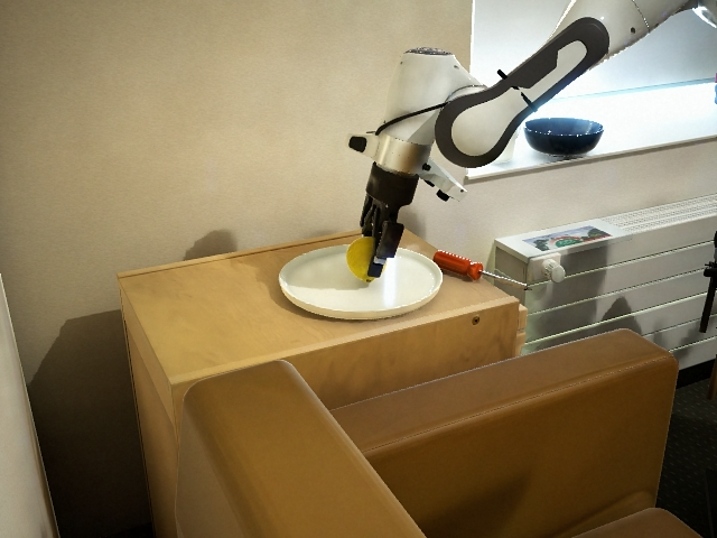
At what distance from the camera does the red screwdriver near column 464, row 263 appear?
(A) 2.9 ft (B) 4.2 ft
(B)
Between pixel column 289, row 62 and the yellow lemon near column 359, row 265, how far is it?
(A) 1.5 ft (B) 3.2 ft
(A)
Guess how far the yellow lemon near column 359, row 265 is from the lens.
(A) 4.0 ft (B) 2.4 ft
(A)
Tell which is farther away: pixel column 368, row 346 or the dark blue bowl near column 551, row 130.
(A) pixel column 368, row 346 (B) the dark blue bowl near column 551, row 130
(B)
